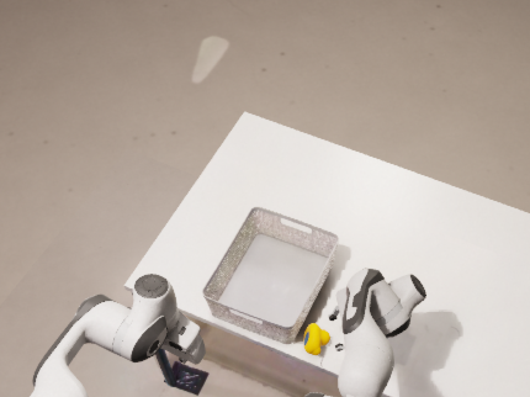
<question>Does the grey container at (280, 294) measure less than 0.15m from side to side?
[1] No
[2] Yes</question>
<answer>1</answer>
